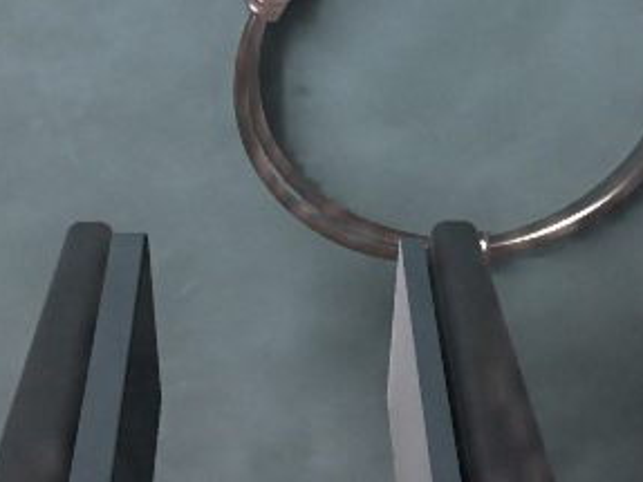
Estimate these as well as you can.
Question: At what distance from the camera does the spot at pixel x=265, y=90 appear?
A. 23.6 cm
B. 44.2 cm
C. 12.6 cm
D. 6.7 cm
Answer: C

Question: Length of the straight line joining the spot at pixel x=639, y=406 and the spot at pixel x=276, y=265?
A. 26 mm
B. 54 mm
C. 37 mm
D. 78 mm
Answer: B

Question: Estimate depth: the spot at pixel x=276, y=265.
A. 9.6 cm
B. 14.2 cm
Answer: B

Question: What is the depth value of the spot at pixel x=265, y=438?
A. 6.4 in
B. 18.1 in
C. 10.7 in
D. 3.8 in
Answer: A

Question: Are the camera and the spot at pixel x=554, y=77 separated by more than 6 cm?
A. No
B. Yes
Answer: B

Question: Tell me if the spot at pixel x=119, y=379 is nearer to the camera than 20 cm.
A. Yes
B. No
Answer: A

